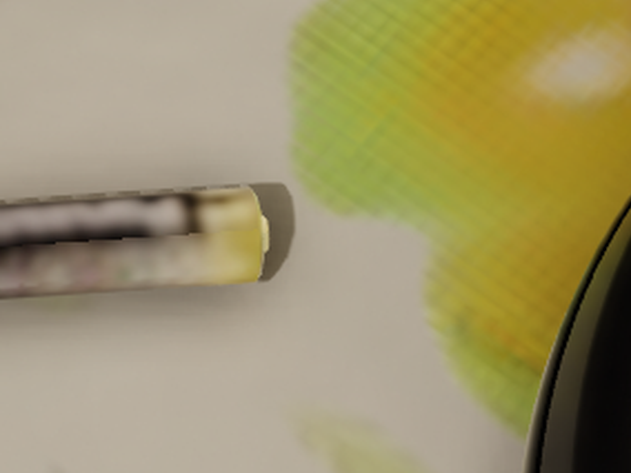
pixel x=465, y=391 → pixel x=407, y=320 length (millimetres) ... 10
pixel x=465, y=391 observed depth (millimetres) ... 495
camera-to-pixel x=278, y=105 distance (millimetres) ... 509
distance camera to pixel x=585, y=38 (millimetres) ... 518
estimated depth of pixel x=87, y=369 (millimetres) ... 490
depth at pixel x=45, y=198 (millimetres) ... 500
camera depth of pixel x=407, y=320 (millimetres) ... 498
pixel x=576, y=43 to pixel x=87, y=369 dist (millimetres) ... 69
